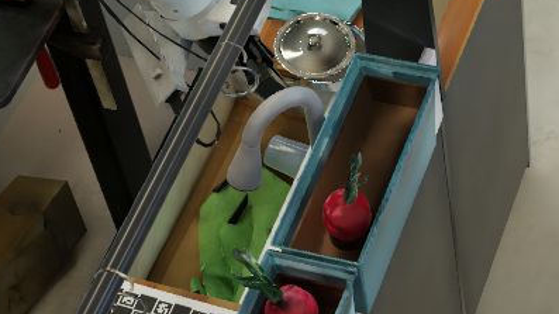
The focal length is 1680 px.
Does the silver pot lid seen at (310, 49) fit in 0.2 meters of space side to side? Format: JSON Answer: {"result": true}
which one closer to camera, the silver pot lid seen at (310, 49) or the brown cardboard box seen at (40, 218)? Format: JSON Answer: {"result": "silver pot lid"}
